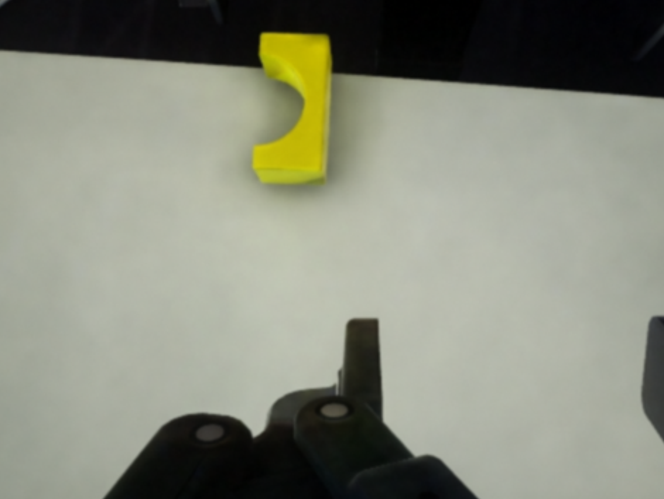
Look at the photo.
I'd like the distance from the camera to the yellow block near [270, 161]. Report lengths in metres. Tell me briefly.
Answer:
Looks like 0.33 meters.
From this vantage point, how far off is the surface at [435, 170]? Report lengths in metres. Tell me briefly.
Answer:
I'd say 0.36 meters.
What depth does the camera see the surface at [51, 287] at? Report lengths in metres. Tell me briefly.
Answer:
Around 0.36 meters.
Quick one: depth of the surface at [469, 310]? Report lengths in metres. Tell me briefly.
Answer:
It's roughly 0.35 meters from the lens.
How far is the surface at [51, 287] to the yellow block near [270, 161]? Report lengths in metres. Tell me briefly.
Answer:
Looks like 0.12 meters.
